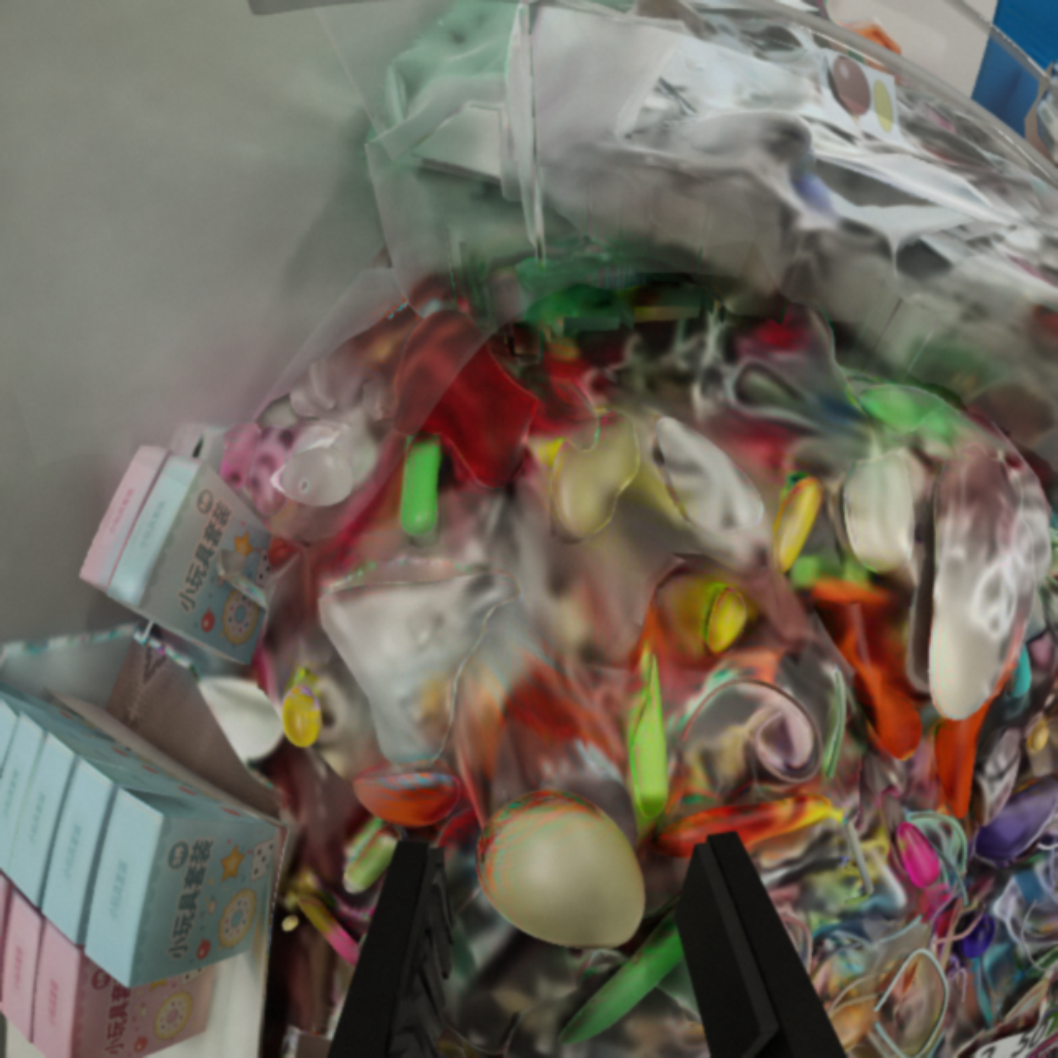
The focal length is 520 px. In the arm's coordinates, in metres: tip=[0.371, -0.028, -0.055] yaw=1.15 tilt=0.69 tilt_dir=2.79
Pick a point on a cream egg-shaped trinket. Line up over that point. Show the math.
Cream egg-shaped trinket: at (589, 862)
Where the gripper would land: (567, 874)
Error right in the image ≈ 0.005 m
Error up in the image ≈ 0.003 m
Image right, in the arm's axes = (cos(yaw), sin(yaw)) = (cos(1.15), sin(1.15)) = (0.408, 0.913)
Image up, in the arm's axes = (-sin(yaw), cos(yaw)) = (-0.913, 0.408)
Move = error right × image right + error up × image up = 0.005 × (0.408, 0.913) + 0.003 × (-0.913, 0.408) = (-0.001, 0.006) m
Goal = tip + move = (0.371, -0.028) + (-0.001, 0.006) = (0.370, -0.022) m
Length of the move = √((-0.001)² + 0.006²) = 0.006 m
Lined up already (within 0.02 m)? 0.006 < 0.02, so yes
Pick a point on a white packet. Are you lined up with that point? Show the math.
White packet: at (432, 643)
Where the gripper would land: (567, 874)
Error right in the image ≈ -0.049 m
Error up in the image ≈ 0.076 m
Image right, in the arm's axes = (cos(yaw), sin(yaw)) = (cos(1.15), sin(1.15)) = (0.408, 0.913)
Image up, in the arm's axes = (-sin(yaw), cos(yaw)) = (-0.913, 0.408)
Move = error right × image right + error up × image up = -0.049 × (0.408, 0.913) + 0.076 × (-0.913, 0.408) = (-0.089, -0.014) m
Goal = tip + move = (0.371, -0.028) + (-0.089, -0.014) = (0.282, -0.042) m
Length of the move = √((-0.089)² + (-0.014)²) = 0.090 m
Lined up (within 0.02 m)? 0.090 ≥ 0.02, so no
